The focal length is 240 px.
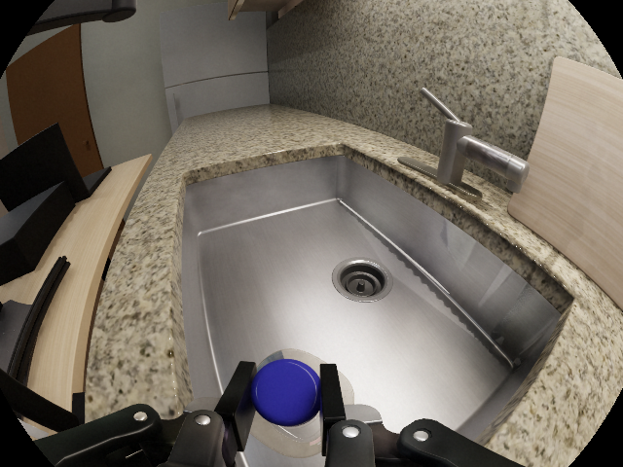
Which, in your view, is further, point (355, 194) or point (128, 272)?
point (355, 194)

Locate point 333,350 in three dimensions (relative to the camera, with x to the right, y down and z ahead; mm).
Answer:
(31, 168, 315)

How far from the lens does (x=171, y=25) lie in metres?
0.974

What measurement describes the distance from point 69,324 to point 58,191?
0.465 m

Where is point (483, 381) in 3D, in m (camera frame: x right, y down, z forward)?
(0.251, 0.217, 0.238)

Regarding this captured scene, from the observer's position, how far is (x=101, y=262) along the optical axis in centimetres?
29.0

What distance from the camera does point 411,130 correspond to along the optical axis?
553 mm

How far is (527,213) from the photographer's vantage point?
0.831 ft

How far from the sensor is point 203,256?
480 mm

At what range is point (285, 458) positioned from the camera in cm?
18.8

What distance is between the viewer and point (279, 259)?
1.563 feet

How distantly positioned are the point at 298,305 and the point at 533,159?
44.9 centimetres

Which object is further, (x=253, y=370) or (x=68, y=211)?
(x=68, y=211)

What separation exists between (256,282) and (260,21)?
1.804m

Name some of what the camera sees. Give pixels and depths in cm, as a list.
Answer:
- black rectangular panel [55, 162]: 36.3 cm

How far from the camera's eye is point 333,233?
1.789ft

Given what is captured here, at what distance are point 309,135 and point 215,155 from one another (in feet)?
0.857

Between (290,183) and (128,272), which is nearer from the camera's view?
(128,272)
